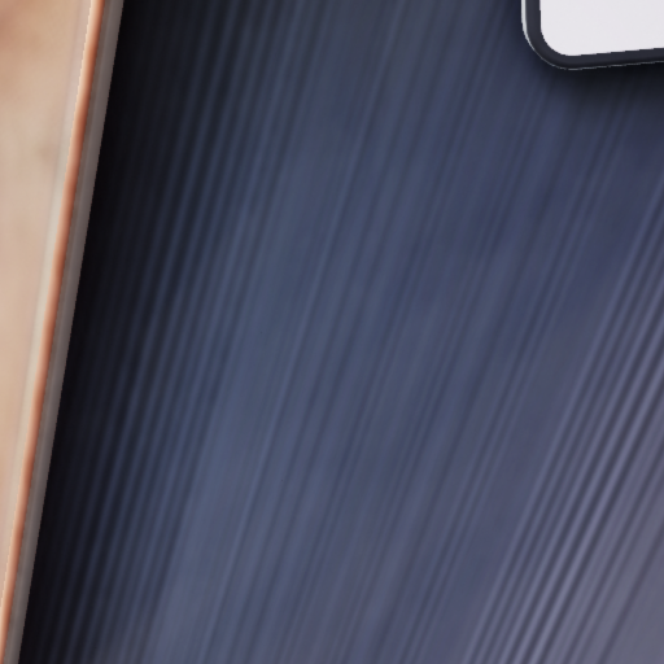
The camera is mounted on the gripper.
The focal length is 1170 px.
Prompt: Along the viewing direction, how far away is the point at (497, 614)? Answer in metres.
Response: 0.275m.

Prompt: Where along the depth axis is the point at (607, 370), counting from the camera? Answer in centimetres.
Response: 25.0cm.

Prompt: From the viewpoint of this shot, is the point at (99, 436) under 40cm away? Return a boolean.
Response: True

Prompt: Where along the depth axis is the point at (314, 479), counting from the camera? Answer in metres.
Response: 0.262m.

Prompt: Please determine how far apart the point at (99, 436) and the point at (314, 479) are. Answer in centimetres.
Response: 4.9cm.

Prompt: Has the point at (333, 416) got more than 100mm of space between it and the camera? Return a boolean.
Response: True

